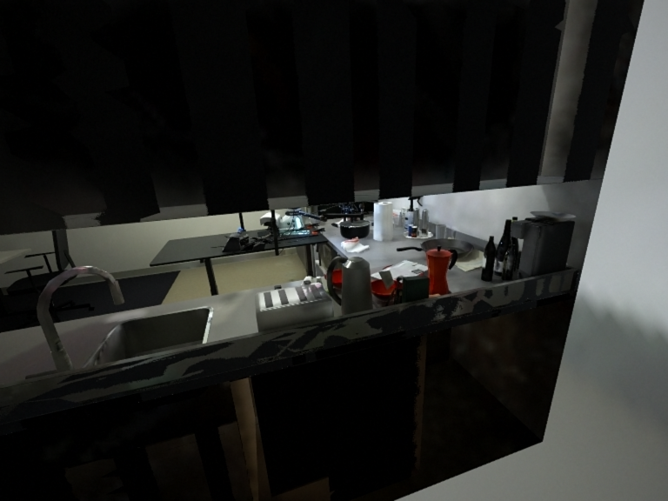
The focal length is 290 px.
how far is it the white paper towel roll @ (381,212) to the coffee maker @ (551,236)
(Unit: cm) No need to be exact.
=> About 111cm apart.
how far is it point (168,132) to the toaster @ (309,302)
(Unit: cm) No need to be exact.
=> About 71cm apart.
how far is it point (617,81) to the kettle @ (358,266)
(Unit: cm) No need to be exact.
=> About 118cm apart.
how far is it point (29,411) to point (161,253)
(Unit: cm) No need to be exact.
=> About 139cm apart.
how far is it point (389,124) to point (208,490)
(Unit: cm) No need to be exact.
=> About 172cm apart.
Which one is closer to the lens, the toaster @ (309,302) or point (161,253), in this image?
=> The toaster @ (309,302).
